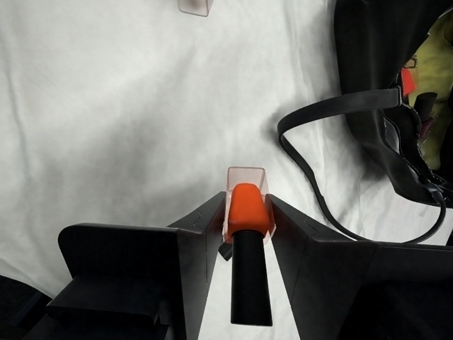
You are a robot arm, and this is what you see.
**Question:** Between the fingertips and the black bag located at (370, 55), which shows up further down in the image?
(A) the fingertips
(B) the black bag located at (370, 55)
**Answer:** A

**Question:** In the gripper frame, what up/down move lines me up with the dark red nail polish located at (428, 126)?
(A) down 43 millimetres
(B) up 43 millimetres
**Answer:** B

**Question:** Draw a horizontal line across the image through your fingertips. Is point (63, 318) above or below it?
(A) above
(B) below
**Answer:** B

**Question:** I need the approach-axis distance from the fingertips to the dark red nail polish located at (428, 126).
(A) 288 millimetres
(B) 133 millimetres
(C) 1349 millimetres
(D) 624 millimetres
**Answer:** B

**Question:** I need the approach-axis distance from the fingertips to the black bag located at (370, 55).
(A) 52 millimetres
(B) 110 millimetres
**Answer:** B

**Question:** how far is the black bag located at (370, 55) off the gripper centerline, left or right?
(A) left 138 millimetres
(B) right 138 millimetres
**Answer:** B

